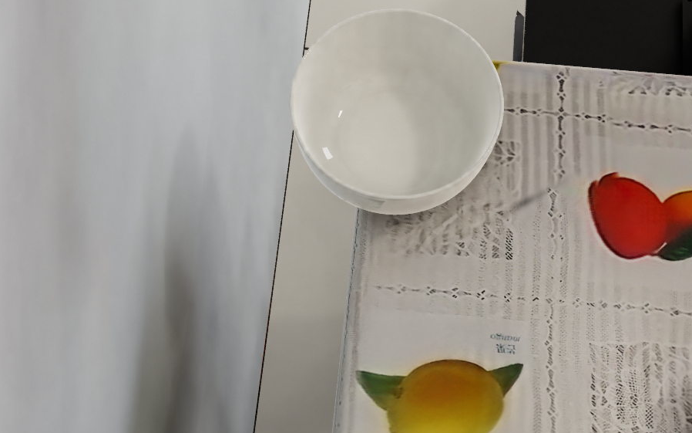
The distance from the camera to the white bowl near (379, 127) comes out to 0.775 m.
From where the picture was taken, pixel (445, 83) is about 0.776 m away.
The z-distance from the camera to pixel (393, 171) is 0.763 m.
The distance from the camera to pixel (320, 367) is 1.487 m.
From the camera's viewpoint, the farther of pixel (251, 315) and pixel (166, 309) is pixel (251, 315).
